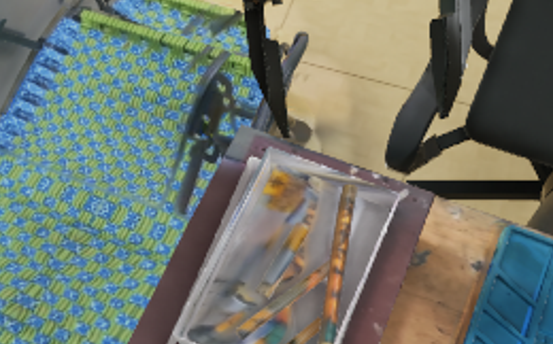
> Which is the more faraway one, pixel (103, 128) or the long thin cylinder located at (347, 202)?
Pixel (103, 128).
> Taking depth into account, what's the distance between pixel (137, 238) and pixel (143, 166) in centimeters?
14.2cm.
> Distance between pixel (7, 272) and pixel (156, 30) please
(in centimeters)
54.8cm.
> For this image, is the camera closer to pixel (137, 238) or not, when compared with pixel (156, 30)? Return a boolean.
True
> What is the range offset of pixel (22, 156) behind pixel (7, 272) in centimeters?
16.1cm.
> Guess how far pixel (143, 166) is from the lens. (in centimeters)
117.5cm.
